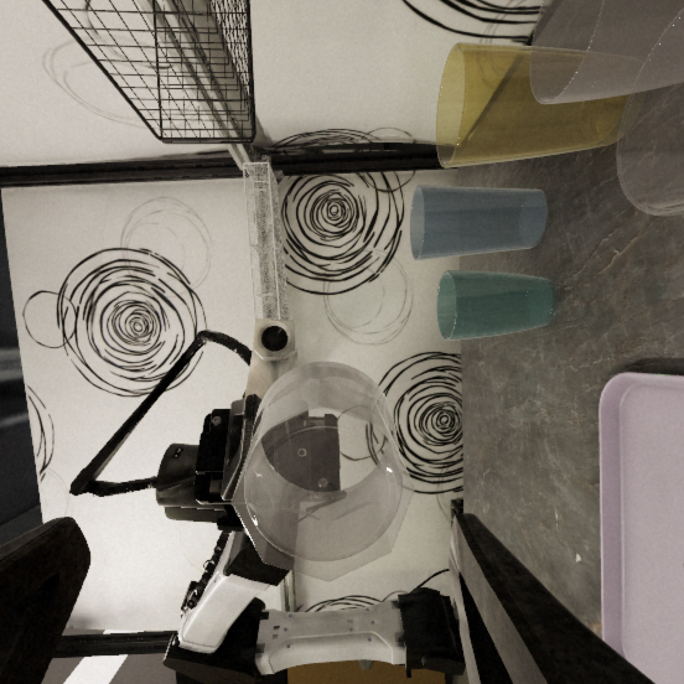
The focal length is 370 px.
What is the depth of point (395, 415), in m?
0.819
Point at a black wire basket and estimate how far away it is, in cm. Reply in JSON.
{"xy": [252, 82], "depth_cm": 33.5}
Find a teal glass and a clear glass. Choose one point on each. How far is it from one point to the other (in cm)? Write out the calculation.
Teal glass: at (522, 296), depth ≈ 39.2 cm
Clear glass: at (319, 511), depth ≈ 13.7 cm
Difference across the image ≈ 23.5 cm
Depth difference = 39.2 − 13.7 = 25.5 cm
Total distance = √(difference across the image² + depth difference²) = √(23.5² + 25.5²) = 34.7 cm
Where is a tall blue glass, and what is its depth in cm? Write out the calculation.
Location: (459, 211)
Opposite edges: (410, 222), (547, 222)
Apparent size = 547 − 410 = 137 px
Actual size ≈ 15.7 cm
Distance from the camera = focal length × actual size ÷ apparent size = 370 × 15.7 ÷ 137 = 42.4 cm
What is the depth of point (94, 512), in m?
0.832
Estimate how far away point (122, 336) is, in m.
0.799
